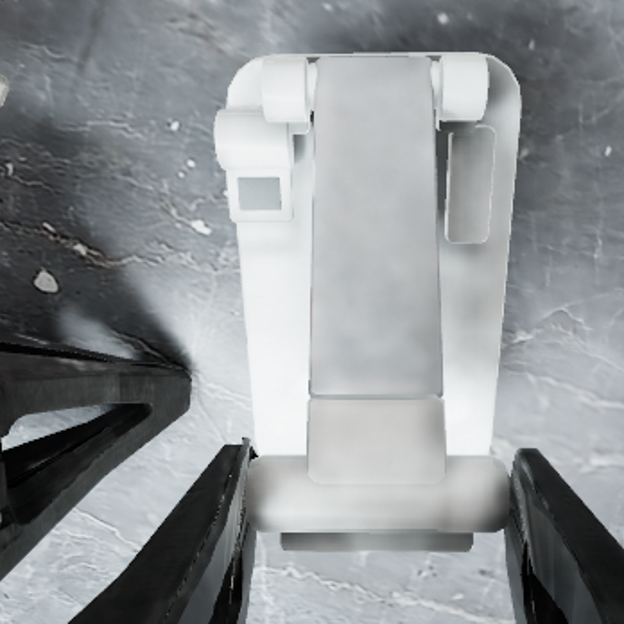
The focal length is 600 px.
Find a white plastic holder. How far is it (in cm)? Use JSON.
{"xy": [368, 142], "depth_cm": 11.4}
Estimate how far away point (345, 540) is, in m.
0.105
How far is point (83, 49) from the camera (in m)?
0.177
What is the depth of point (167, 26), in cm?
17.5
